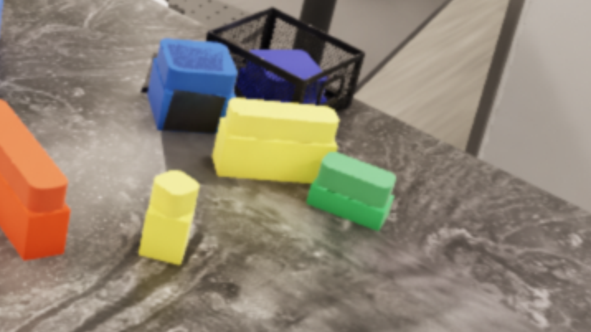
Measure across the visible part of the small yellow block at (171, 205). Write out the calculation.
Physical size: about 6.6 cm
Opposite edges: (160, 260), (179, 172)
Apparent size = sqrt((179 - 160)^2 + (260 - 172)^2) = 90 px
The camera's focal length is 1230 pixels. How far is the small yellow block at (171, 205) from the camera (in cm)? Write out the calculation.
Distance = focal length * physical size / apparent size = 1230 * 6.6 / 90 = 90.2 cm
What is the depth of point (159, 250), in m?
0.892
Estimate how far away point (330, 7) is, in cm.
127.2
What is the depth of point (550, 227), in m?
1.050
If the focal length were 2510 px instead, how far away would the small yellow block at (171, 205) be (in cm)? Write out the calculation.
Distance = focal length * physical size / apparent size = 2510 * 6.6 / 90 = 184.1 cm
